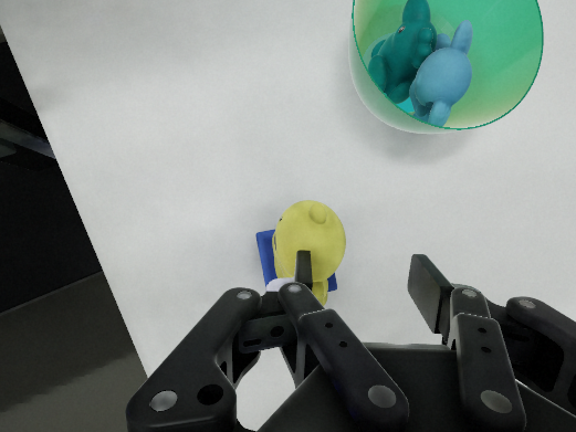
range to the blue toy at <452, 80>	23.2 centimeters
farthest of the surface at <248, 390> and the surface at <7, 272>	The surface at <7, 272>
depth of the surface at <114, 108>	29.1 centimeters
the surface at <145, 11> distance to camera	29.9 centimeters
